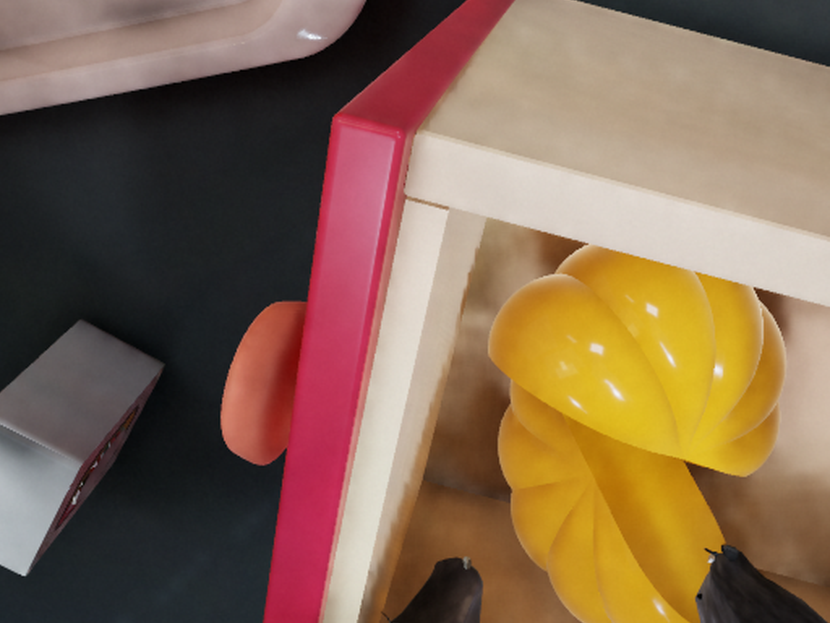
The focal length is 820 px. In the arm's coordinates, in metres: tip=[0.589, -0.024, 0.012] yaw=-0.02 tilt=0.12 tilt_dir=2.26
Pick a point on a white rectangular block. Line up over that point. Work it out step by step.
White rectangular block: at (59, 424)
Where the gripper would land: (588, 409)
Gap right in the picture ≈ -0.103 m
Gap up in the picture ≈ -0.014 m
Picture right, in the arm's axes = (cos(yaw), sin(yaw)) = (cos(-0.02), sin(-0.02)) = (1.000, -0.020)
Picture up, in the arm's axes = (-sin(yaw), cos(yaw)) = (0.020, 1.000)
Move = gap right × picture right + gap up × picture up = -0.103 × (1.000, -0.020) + (-0.014) × (0.020, 1.000) = (-0.103, -0.012) m
Target = tip + move = (0.589, -0.024) + (-0.103, -0.012) = (0.486, -0.036) m
Distance to move = √((-0.103)² + (-0.012)²) = 0.104 m
Already lined up (within 0.02 m)? 0.104 ≥ 0.02, so no
